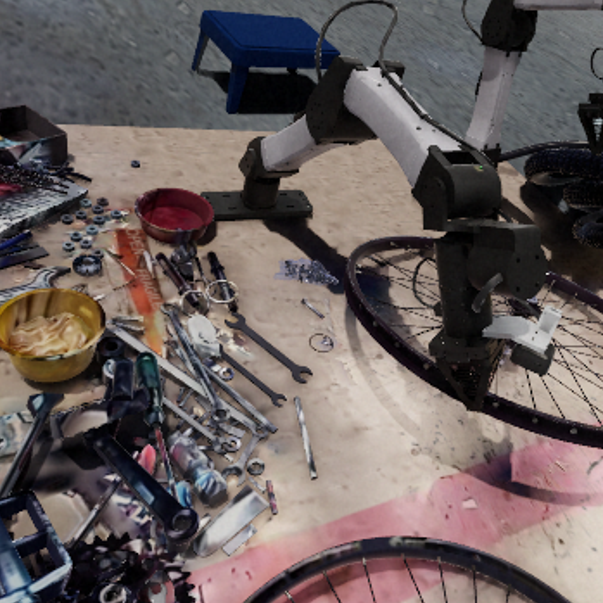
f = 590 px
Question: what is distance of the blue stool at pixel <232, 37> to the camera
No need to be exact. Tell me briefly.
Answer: It's about 135 cm away.

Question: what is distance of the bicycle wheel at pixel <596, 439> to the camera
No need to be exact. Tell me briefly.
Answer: It's about 66 cm away.

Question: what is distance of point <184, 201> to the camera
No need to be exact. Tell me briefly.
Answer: It's about 108 cm away.

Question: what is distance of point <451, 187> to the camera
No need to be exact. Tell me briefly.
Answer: It's about 58 cm away.

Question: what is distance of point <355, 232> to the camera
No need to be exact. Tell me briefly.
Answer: It's about 114 cm away.

